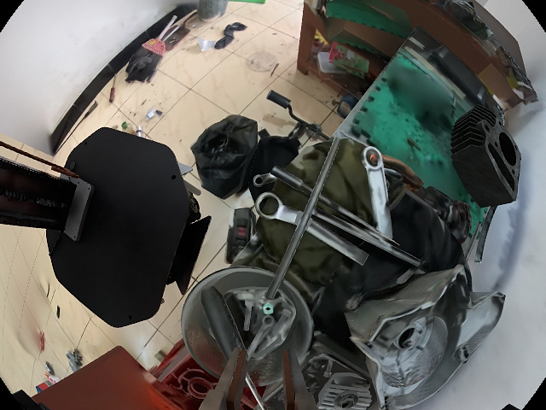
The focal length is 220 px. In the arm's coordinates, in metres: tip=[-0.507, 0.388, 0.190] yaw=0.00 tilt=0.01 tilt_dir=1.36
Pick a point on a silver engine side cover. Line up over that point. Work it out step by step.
Silver engine side cover: pixel (427, 339)
Spot straight below the gripper: (268, 299)
Error right in the image: about 0.197 m
Error up in the image: about -0.064 m
Image right, in the arm's axes = (cos(yaw), sin(yaw)) = (cos(0.00), sin(0.00)) = (1.000, 0.000)
Image up, in the arm's axes = (-sin(yaw), cos(yaw)) = (0.000, 1.000)
Move = error right * image right + error up * image up = 0.197 * (1.000, 0.000) + (-0.064) * (0.000, 1.000) = (0.197, -0.064) m
New position = tip + move = (-0.507, 0.388) + (0.197, -0.064) = (-0.310, 0.324) m
Distance to move = sqrt(0.197^2 + (-0.064)^2) = 0.207 m
Already lined up (within 0.02 m)? 0.207 >= 0.02, so no
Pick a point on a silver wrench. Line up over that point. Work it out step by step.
Silver wrench: pixel (380, 200)
Spot straight below the gripper: (268, 299)
Error right in the image: about 0.129 m
Error up in the image: about 0.112 m
Image right, in the arm's axes = (cos(yaw), sin(yaw)) = (cos(0.00), sin(0.00)) = (1.000, 0.000)
Image up, in the arm's axes = (-sin(yaw), cos(yaw)) = (0.000, 1.000)
Move = error right * image right + error up * image up = 0.129 * (1.000, 0.000) + 0.112 * (0.000, 1.000) = (0.129, 0.112) m
New position = tip + move = (-0.507, 0.388) + (0.129, 0.112) = (-0.378, 0.500) m
Distance to move = sqrt(0.129^2 + 0.112^2) = 0.171 m
Already lined up (within 0.02 m)? 0.171 >= 0.02, so no
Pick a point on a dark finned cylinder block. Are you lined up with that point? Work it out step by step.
Dark finned cylinder block: pixel (472, 139)
Spot straight below the gripper: (268, 299)
Error right in the image: about 0.273 m
Error up in the image: about 0.190 m
Image right, in the arm's axes = (cos(yaw), sin(yaw)) = (cos(0.00), sin(0.00)) = (1.000, 0.000)
Image up, in the arm's axes = (-sin(yaw), cos(yaw)) = (0.000, 1.000)
Move = error right * image right + error up * image up = 0.273 * (1.000, 0.000) + 0.190 * (0.000, 1.000) = (0.273, 0.190) m
New position = tip + move = (-0.507, 0.388) + (0.273, 0.190) = (-0.234, 0.578) m
Distance to move = sqrt(0.273^2 + 0.190^2) = 0.333 m
Lined up (within 0.02 m)? 0.333 >= 0.02, so no
